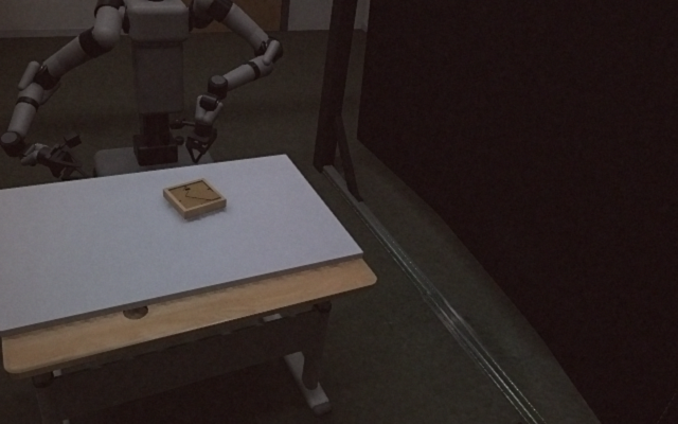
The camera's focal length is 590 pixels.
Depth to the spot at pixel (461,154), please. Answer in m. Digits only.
2.3

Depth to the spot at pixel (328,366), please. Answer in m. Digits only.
1.9

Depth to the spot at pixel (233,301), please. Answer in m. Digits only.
1.3

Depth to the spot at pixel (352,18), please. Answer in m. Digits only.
2.5

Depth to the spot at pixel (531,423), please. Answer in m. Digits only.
1.8

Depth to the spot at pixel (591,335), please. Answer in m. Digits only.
1.7

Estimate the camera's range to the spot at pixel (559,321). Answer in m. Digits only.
1.9

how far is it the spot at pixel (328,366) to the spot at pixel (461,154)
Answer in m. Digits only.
0.9

